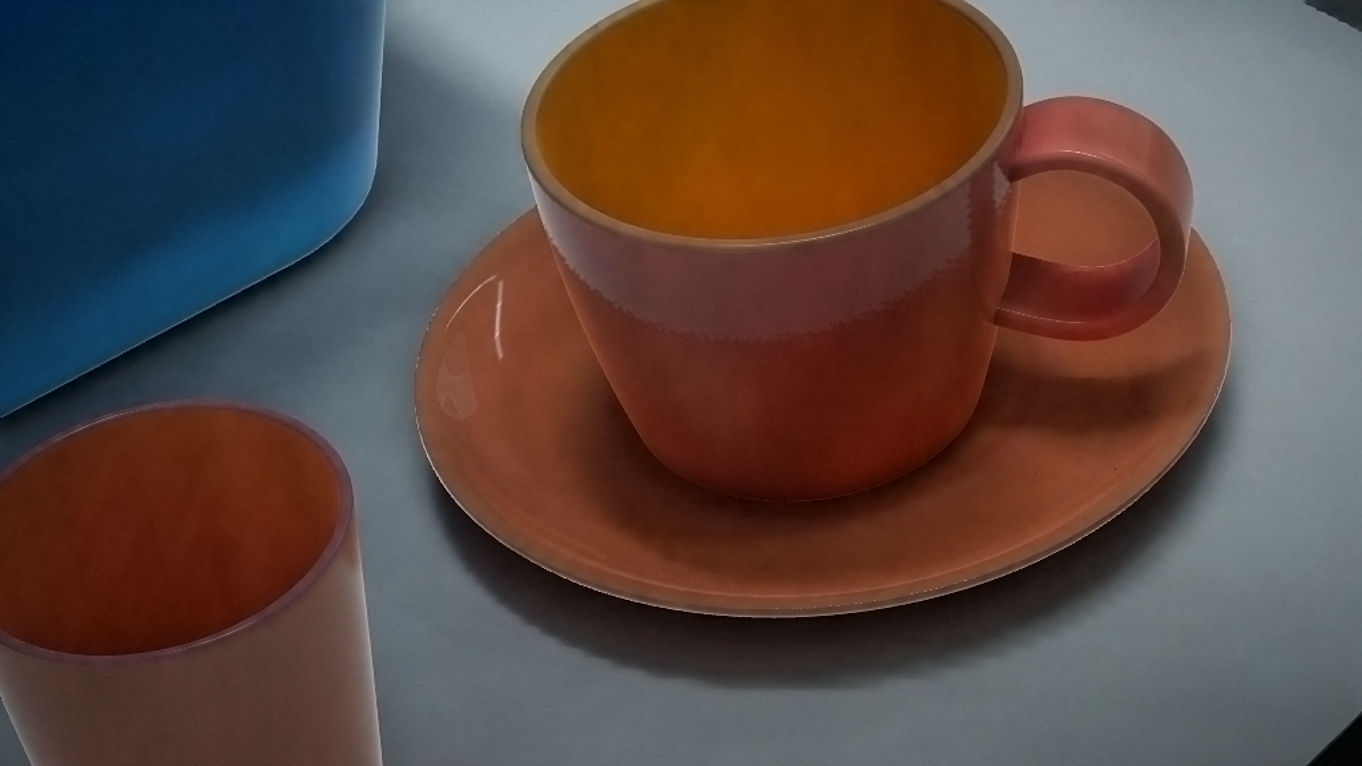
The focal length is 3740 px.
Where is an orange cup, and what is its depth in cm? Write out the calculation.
Position in the image: (690, 220)
Edge pixels: (590, 344), (1022, 85)
Apparent size = √((1022 − 590)² + (344 − 85)²) = 504 px
True size ≈ 5.7 cm
Distance from the camera = focal length × true size / apparent size = 3740 × 5.7 / 504 = 42.3 cm
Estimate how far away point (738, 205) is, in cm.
46.3
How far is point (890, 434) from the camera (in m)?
0.430
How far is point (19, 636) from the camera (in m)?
0.384
